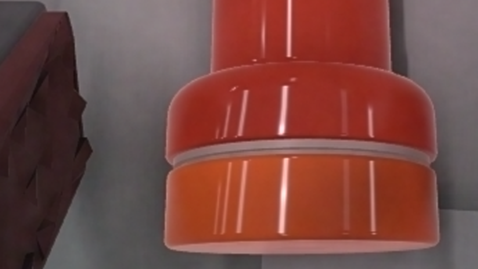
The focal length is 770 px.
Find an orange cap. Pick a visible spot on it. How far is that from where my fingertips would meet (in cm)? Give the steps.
Where the fingertips would meet: at (298, 90), depth ≈ 7.4 cm
Orange cap: at (229, 200), depth ≈ 6.2 cm
Forward = object depth − fingertip depth = 6.2 − 7.4 = -1.2 cm
Right of the fingertips ≈ -0.5 cm
Down from the fingertips ≈ 0.8 cm
Straight-line distance = √(forward² + right² + down²) = √((-1.2)² + (-0.5)² + 0.8²) = 1.5 cm
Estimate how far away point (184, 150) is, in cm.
6.7
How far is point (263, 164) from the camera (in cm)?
6.2
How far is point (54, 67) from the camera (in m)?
0.06
